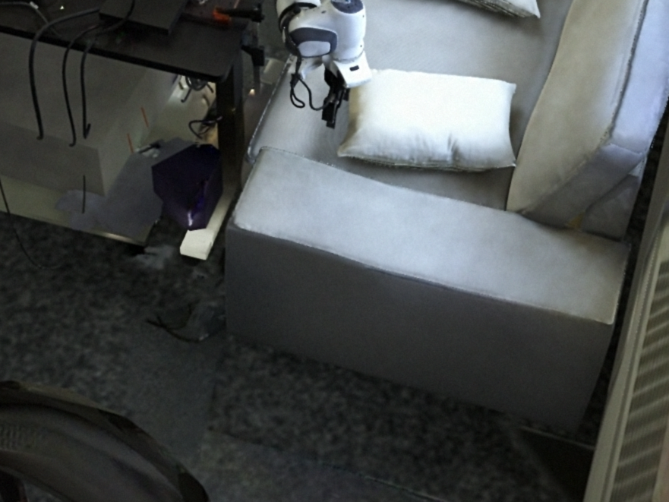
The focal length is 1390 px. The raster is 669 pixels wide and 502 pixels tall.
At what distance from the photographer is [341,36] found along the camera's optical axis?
115.25 inches

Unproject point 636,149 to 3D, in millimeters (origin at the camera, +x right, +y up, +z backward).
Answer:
(619, 207, -2831)

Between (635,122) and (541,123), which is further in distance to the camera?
(541,123)

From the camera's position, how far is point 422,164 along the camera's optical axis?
3.210 metres

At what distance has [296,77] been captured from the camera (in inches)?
118.71

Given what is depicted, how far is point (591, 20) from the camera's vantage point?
3.227 meters

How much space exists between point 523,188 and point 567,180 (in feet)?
0.543

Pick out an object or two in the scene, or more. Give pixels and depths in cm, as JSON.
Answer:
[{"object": "couch back cushion", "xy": [564, 133], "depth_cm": 299.9}, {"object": "dark cable", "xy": [97, 10], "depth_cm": 303.0}]

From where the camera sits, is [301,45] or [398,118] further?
[398,118]

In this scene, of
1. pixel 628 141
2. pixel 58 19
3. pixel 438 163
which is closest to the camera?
pixel 628 141

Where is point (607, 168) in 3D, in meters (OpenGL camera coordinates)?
(0.568, 0.172, -2.871)

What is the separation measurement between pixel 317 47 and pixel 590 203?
0.671 metres

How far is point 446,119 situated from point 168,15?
679 millimetres

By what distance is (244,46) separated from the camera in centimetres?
312.1

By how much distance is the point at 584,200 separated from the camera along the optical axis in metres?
2.963

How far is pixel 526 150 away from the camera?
316.8 centimetres

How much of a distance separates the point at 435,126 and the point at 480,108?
0.416 feet

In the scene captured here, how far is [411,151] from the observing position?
3182 millimetres
